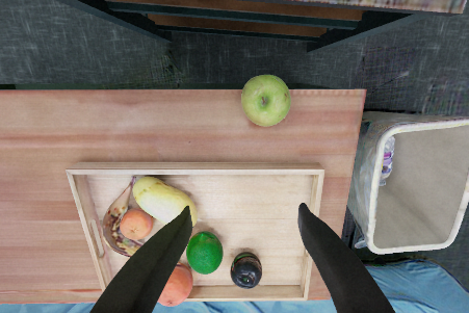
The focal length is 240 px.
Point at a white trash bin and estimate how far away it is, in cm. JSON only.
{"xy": [390, 219], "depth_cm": 69.3}
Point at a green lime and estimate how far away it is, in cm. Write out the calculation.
Pixel: (201, 245)
Edges: (190, 267), (218, 239)
Apparent span = √((218 − 190)² + (267 − 239)²) = 40 px
Physical span ≈ 6.6 cm
Depth = focal length × physical span / apparent span = 240 × 6.6 / 40 = 39.6 cm
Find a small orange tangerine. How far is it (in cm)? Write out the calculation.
Pixel: (132, 220)
Edges: (123, 214), (148, 234)
Apparent span = √((148 − 123)² + (234 − 214)²) = 32 px
Physical span ≈ 5.3 cm
Depth = focal length × physical span / apparent span = 240 × 5.3 / 32 = 39.8 cm
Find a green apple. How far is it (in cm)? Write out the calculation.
Pixel: (275, 99)
Edges: (266, 75), (266, 126)
Apparent span = 126 − 75 = 51 px
Physical span ≈ 6.8 cm
Depth = focal length × physical span / apparent span = 240 × 6.8 / 51 = 32.0 cm
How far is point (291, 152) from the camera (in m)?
0.41
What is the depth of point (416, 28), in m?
0.77
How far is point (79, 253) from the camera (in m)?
0.49
